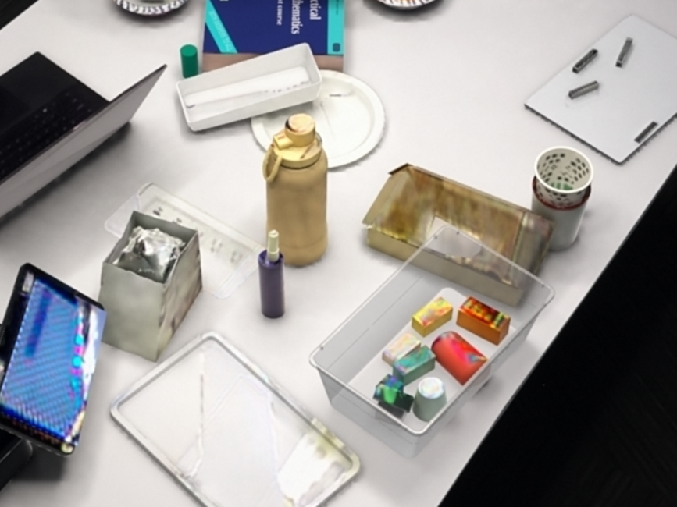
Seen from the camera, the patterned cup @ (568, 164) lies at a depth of 2.5 m.
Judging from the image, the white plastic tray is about 0.2 m long.
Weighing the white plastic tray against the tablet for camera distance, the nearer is the tablet.
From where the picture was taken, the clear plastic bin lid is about 2.3 m away.
